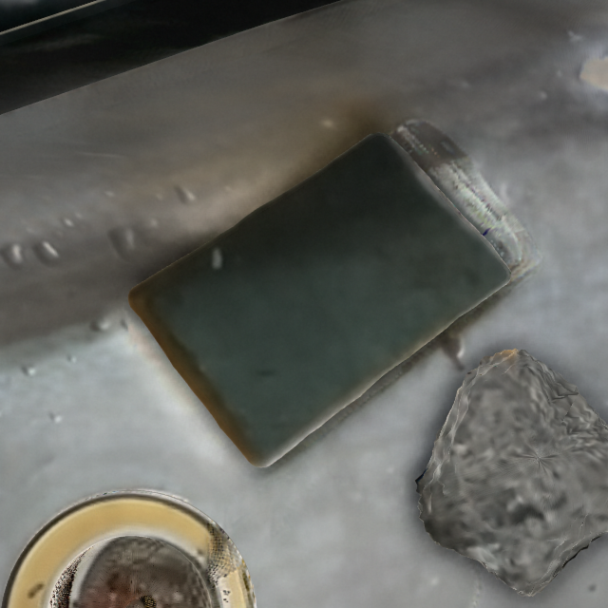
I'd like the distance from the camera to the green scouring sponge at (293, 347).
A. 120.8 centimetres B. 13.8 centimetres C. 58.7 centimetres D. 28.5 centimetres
D. 28.5 centimetres
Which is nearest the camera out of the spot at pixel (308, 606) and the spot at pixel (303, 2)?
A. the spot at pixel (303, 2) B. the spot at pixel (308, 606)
A. the spot at pixel (303, 2)
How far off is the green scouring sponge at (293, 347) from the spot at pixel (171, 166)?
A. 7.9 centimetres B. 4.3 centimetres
A. 7.9 centimetres
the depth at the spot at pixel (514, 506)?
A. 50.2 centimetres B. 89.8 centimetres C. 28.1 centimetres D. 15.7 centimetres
C. 28.1 centimetres
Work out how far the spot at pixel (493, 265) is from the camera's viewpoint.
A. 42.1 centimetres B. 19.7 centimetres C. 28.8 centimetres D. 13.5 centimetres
C. 28.8 centimetres
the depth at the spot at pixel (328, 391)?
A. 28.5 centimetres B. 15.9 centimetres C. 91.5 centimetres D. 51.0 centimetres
A. 28.5 centimetres
